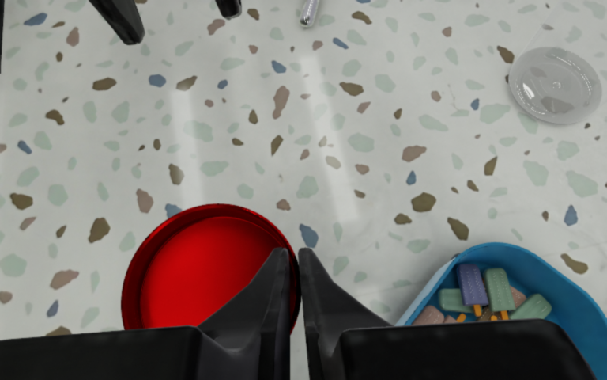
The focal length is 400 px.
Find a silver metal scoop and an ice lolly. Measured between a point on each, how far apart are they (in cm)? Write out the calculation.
Silver metal scoop: pixel (307, 9), depth ≈ 35.3 cm
Ice lolly: pixel (464, 273), depth ≈ 27.0 cm
Offset in the image plane ≈ 23.8 cm
Depth offset = 35.3 - 27.0 = 8.3 cm
Straight-line distance = √(offset in the image plane² + depth offset²) = √(23.8² + 8.3²) = 25.2 cm
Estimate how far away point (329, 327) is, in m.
0.079
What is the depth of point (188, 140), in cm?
32.4
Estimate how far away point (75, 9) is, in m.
0.373
